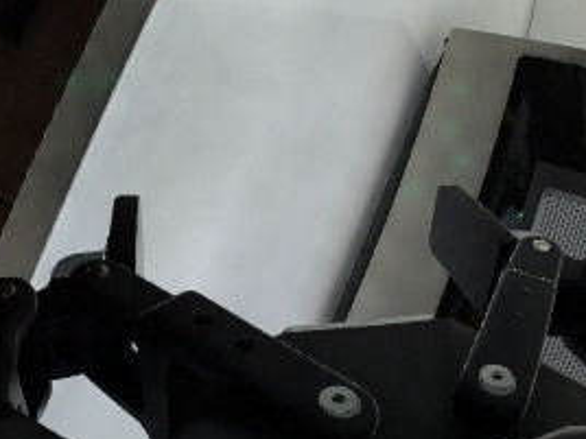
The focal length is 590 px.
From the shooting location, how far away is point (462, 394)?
8.3 cm

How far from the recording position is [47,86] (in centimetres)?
26.9

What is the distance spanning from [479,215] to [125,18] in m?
0.176

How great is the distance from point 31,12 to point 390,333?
291mm

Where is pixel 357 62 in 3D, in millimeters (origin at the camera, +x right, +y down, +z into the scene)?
(46, -105, 385)

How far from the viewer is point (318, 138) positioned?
369 millimetres

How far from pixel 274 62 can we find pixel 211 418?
0.838ft

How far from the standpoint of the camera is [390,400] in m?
0.088

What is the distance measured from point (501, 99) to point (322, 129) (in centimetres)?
15.2

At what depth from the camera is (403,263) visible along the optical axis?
42.5 centimetres

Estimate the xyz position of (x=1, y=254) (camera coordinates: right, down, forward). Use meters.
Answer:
(-0.129, 0.017, 0.238)

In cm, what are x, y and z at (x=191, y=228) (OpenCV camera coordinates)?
(-5.1, 0.5, 29.4)

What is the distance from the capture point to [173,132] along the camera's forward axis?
26.4cm

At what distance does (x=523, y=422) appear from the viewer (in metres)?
0.084

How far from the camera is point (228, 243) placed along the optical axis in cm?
32.3

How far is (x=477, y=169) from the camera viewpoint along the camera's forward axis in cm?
41.7
